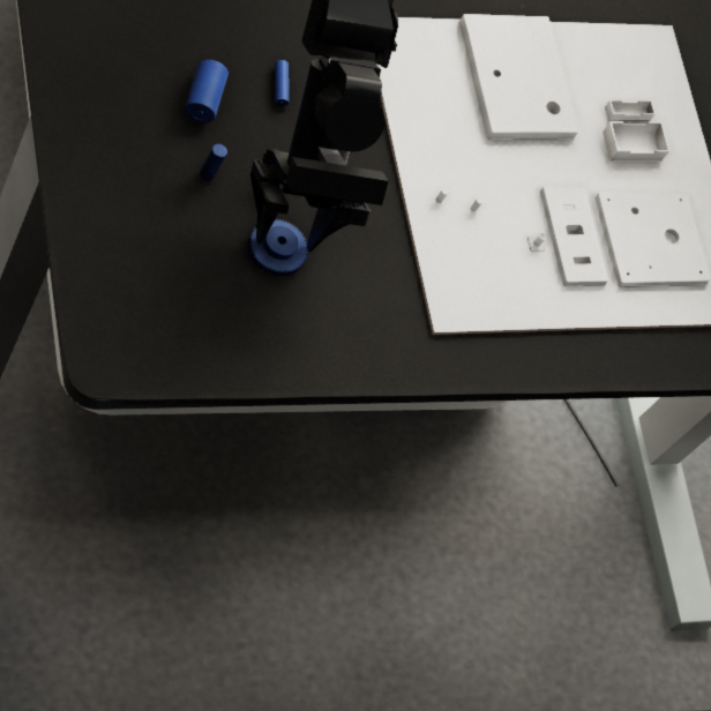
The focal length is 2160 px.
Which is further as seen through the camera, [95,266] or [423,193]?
[423,193]

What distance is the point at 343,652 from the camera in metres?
3.06

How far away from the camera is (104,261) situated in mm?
2125

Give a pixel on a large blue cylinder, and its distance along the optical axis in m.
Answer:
(209, 88), 2.215 m

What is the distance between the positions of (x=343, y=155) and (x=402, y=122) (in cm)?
24.1

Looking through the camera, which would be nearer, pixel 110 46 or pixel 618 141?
pixel 110 46

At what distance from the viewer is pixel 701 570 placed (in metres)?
3.27

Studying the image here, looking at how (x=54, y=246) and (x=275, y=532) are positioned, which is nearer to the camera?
(x=54, y=246)

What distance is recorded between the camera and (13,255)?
2.34 meters

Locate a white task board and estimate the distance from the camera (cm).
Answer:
(546, 158), 235.3 cm

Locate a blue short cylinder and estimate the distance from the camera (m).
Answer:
(216, 154), 2.163 m

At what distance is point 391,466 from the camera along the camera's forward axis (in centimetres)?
321.7

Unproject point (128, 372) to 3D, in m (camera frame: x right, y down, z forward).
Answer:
(-0.219, 0.016, 2.081)

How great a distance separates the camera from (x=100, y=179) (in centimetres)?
216.5

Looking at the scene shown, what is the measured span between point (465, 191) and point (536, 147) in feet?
0.36

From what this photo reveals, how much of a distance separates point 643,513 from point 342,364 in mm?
1268

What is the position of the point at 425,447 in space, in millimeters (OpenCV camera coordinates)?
(105, 138, 3250)

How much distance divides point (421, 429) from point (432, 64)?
1001 millimetres

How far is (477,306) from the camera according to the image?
2.24m

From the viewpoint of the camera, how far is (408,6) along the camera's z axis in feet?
7.84
